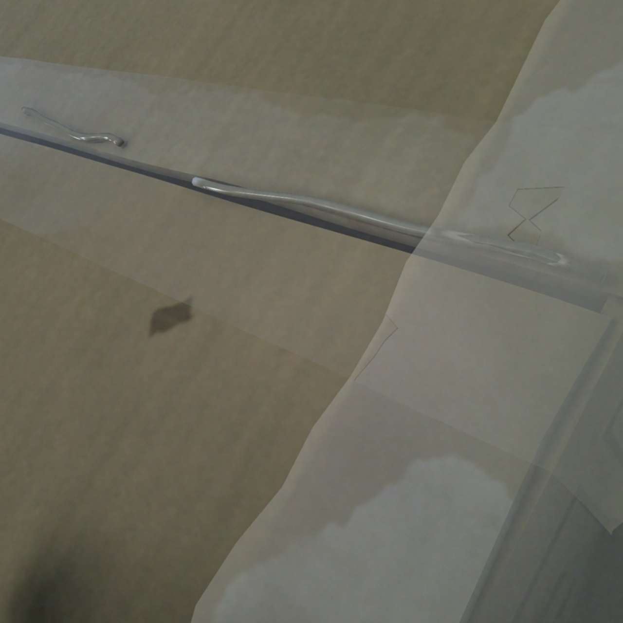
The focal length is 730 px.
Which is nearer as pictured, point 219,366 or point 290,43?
point 219,366

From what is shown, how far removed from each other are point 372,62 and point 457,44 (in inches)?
0.64

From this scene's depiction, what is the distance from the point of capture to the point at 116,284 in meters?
0.14

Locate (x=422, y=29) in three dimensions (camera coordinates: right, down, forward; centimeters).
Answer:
(2.0, -5.0, 13.0)

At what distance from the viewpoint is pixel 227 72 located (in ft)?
0.51

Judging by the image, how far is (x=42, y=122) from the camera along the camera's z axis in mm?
185

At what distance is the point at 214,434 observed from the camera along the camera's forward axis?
0.362ft

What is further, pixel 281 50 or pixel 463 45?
pixel 281 50

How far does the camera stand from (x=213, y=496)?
4.14 inches

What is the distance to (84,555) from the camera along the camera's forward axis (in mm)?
112

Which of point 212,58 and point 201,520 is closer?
point 201,520

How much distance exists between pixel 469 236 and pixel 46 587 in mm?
83

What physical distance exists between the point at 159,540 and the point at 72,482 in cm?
2.3

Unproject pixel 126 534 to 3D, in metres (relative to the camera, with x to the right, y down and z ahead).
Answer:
(-0.028, 0.033, 0.110)

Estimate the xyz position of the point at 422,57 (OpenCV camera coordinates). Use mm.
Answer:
(19, -44, 126)

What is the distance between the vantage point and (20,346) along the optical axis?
146 millimetres

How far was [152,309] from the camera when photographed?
13.1cm

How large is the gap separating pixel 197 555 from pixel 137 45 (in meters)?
0.13

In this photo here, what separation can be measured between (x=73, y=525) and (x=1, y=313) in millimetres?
59

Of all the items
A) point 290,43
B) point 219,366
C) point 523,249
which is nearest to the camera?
point 523,249

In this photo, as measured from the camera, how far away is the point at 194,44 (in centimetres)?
16.7

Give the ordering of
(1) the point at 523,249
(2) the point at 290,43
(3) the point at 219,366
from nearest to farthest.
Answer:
(1) the point at 523,249 → (3) the point at 219,366 → (2) the point at 290,43

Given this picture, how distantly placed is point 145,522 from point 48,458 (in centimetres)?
2.8
